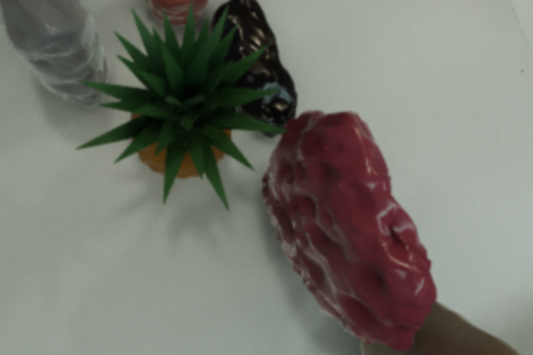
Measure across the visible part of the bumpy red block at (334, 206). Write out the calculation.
Physical size ~ 15.7 cm
Edge pixels: (294, 118), (401, 350)
Apparent size = sqrt((401 - 294)**2 + (350 - 118)**2) = 255 px
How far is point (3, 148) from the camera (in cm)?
40.8
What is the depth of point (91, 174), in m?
0.42
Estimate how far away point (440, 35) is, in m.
0.54
